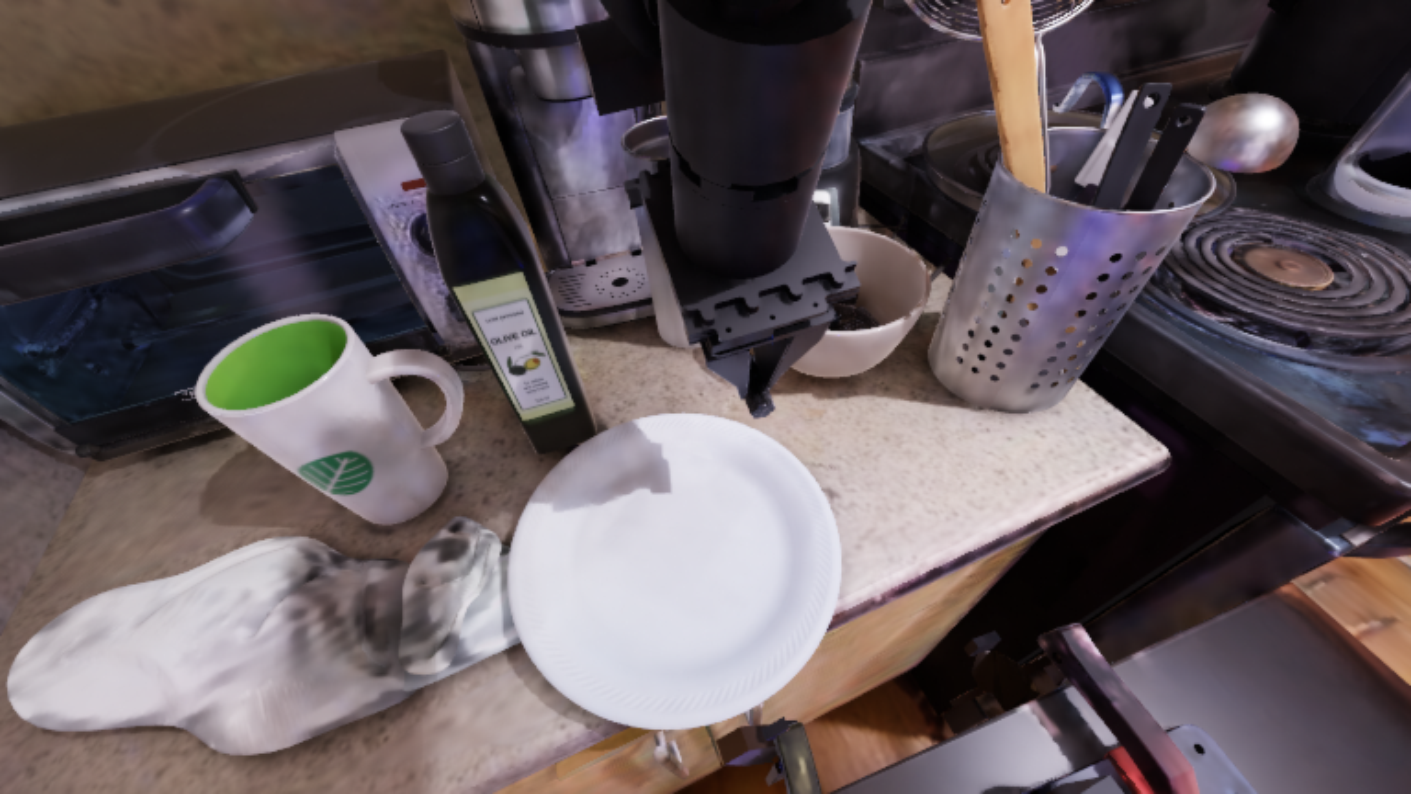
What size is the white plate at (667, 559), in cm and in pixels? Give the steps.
Real size ≈ 21.5 cm
Edges: (507, 571), (840, 571)
Size in pixels = 840 - 507 = 333 px
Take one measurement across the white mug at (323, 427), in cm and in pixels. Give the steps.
Real size ≈ 9.0 cm
Edges: (294, 474), (371, 354)
Size in pixels = √((371 - 294)² + (474 - 354)²) = 143 px
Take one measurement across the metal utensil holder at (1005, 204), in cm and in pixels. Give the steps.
Real size ≈ 12.0 cm
Edges: (980, 207), (1125, 312)
Size in pixels = √((1125 - 980)² + (312 - 207)²) = 179 px
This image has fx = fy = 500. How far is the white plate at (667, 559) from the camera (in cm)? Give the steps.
Distance from the camera = focal length · real size / size in pixels = 500 · 21.5 / 333 = 32.3 cm
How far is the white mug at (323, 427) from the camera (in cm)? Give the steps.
Distance from the camera = focal length · real size / size in pixels = 500 · 9.0 / 143 = 31.5 cm
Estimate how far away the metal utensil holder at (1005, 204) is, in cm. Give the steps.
Distance from the camera = focal length · real size / size in pixels = 500 · 12.0 / 179 = 33.5 cm
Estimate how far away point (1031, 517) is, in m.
0.359
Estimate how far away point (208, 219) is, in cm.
32.1
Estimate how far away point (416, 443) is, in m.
0.363
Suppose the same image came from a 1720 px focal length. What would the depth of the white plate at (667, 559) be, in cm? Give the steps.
Distance from the camera = focal length · real size / size in pixels = 1720 · 21.5 / 333 = 111.1 cm
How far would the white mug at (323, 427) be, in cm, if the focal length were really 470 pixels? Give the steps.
Distance from the camera = focal length · real size / size in pixels = 470 · 9.0 / 143 = 29.6 cm
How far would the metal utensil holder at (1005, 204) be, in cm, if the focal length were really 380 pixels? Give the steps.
Distance from the camera = focal length · real size / size in pixels = 380 · 12.0 / 179 = 25.5 cm
